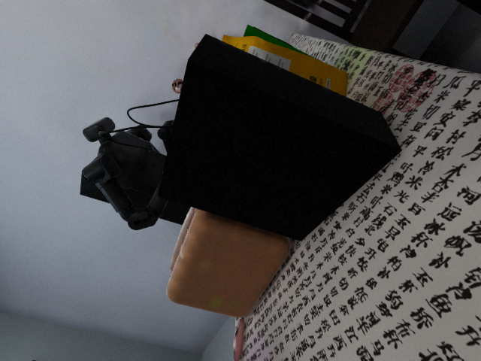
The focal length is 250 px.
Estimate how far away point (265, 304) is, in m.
0.60
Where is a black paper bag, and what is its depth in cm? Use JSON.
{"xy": [289, 163], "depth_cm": 39.0}
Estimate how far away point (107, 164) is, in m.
1.15
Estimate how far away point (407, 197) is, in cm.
31.7
